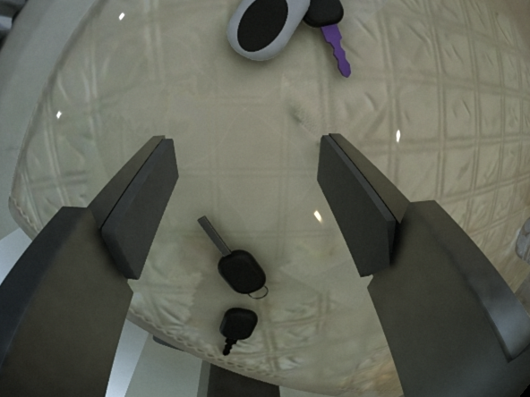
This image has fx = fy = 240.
Which way should I jog the tool to line it up with pixel [226, 259], left or right?
left
Which way is pixel [260, 7] from the fingertips, left or right, and how far, in inches? Count right as positive.
0.3
Please give the horizontal and the vertical move that line up the jaws with the black car key seen at [246, 322]. (Unit: inches) Count right and up as positive.
(0.0, -5.7)
The black car key seen at [246, 322]: how far in front of the fingers, along the direction the hand points, in inches?
0.5
How much should the end effector move right or left, up or down, and forward or back to get to the black key fob seen at [242, 277], in inches? Use signs: + is right and up and forward.
(-0.1, -3.9, 1.0)
I'm the arm. In my wrist camera, how far is pixel [260, 7] above or below where I'm pointing, in inches? Positive means up.
2.2
Compute the up-down displacement of pixel [226, 259] from the gripper's pointing axis in the end effector's frame. (Unit: inches) Use signs: + is up.
-3.4
